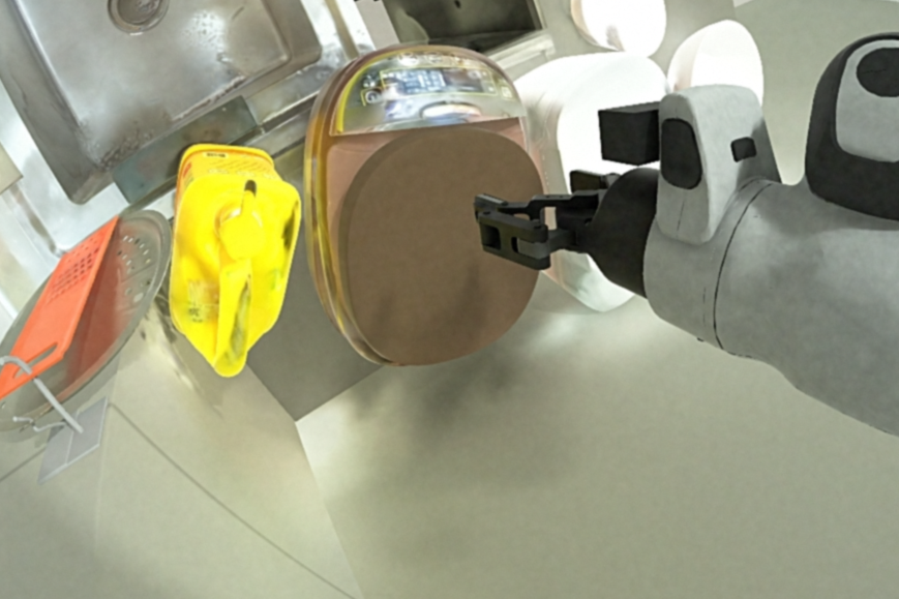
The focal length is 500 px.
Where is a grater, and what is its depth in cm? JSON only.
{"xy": [60, 317], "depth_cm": 30.4}
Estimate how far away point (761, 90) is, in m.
0.904
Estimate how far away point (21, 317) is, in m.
0.410
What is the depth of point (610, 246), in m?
0.258
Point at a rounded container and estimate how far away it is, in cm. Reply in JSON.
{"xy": [463, 112], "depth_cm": 49.0}
